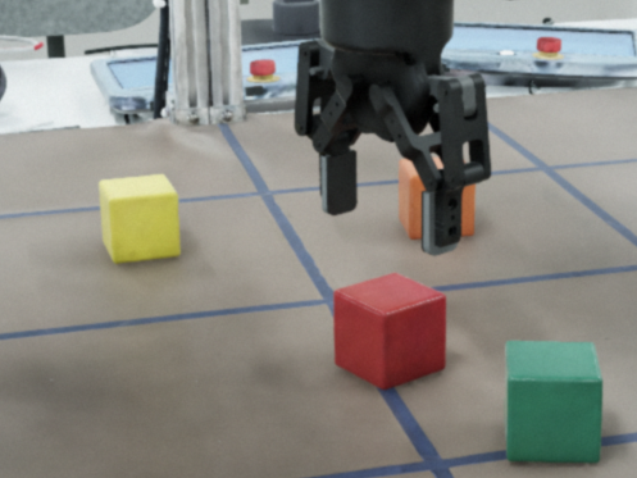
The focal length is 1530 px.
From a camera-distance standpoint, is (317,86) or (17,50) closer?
(317,86)

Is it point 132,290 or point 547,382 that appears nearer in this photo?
point 547,382

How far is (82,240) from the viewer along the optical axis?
115.0cm

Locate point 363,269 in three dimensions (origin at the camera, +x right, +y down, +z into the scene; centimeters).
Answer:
(3.2, 2.2, 108.2)

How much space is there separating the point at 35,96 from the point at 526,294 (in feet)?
3.28

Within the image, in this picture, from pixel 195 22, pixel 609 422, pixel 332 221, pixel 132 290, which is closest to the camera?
pixel 609 422

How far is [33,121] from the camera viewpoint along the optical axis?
177.7cm

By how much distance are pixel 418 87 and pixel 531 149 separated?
1.765 feet

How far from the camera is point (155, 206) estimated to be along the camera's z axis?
43.02 inches

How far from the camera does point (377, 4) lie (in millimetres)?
818

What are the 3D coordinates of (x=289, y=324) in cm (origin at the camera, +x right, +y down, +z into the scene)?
(-1.9, 5.5, 99.2)

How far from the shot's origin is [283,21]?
2.15 m

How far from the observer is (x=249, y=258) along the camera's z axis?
110.8 cm

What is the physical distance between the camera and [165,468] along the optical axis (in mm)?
814

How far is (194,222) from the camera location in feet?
3.89

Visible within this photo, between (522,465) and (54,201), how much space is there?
55.6cm

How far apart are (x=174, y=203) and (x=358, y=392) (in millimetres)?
263
